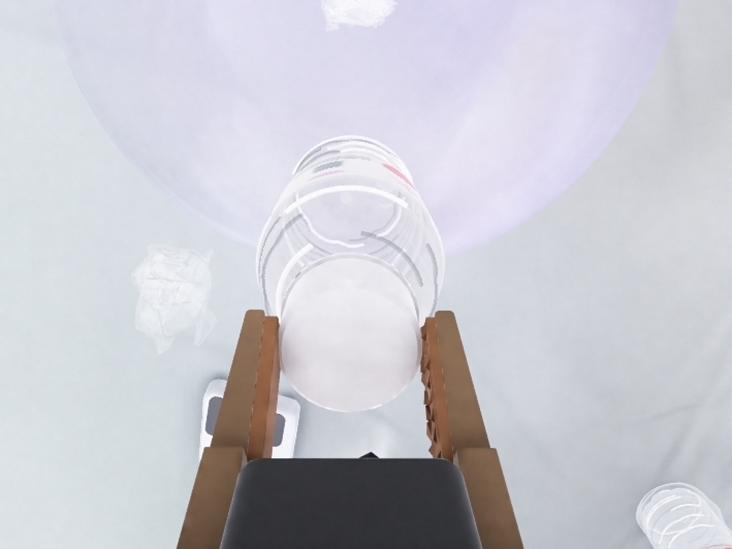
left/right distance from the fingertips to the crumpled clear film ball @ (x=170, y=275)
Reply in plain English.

For the crumpled clear film ball @ (x=170, y=275): 5 inches to the left.

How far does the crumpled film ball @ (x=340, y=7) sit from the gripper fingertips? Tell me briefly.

My estimate: 12 inches.

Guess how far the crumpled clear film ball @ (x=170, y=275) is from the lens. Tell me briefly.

Around 16 inches.

